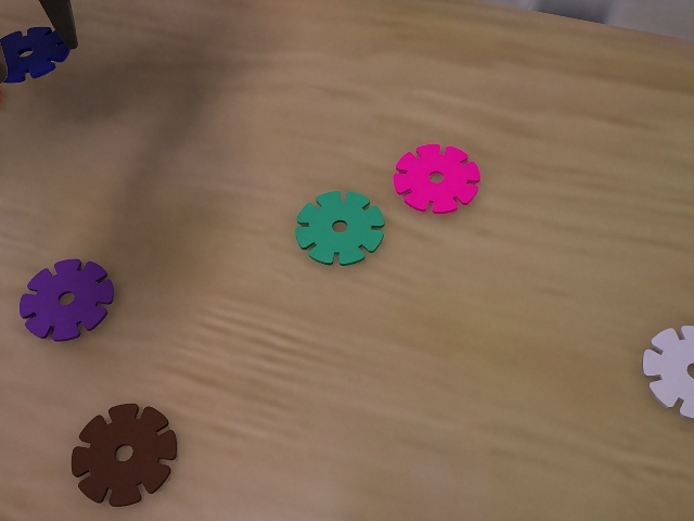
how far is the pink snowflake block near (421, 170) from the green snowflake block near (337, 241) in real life 0.045 m
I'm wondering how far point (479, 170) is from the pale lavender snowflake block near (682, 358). 0.101 m
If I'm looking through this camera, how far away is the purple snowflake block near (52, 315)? 0.280 m
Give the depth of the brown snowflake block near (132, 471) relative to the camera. 0.248 m
